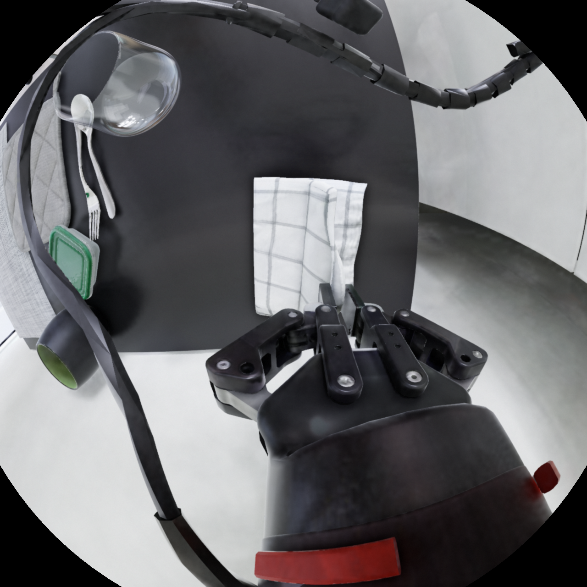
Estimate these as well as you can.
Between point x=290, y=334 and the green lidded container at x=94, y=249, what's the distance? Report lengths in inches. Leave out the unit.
10.6

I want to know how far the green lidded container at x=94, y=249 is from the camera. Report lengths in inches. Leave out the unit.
8.3

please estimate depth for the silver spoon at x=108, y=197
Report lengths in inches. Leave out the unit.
7.6

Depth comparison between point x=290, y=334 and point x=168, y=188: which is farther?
point x=168, y=188

